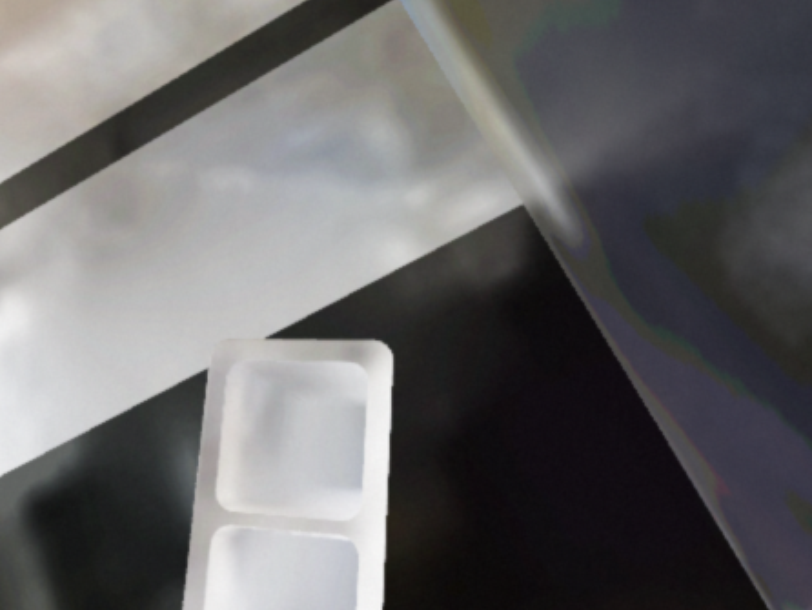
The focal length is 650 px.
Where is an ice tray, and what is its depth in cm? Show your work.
Pixel: (261, 599)
Endpoints: (193, 520), (385, 528)
Size in pixels = sqrt((385 - 193)**2 + (528 - 520)**2) = 192 px
True size ~ 5.1 cm
Depth = focal length * true size / size in pixels = 650 * 5.1 / 192 = 17.3 cm
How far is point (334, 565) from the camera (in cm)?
20.8
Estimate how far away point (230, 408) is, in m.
0.176
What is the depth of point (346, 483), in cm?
21.3
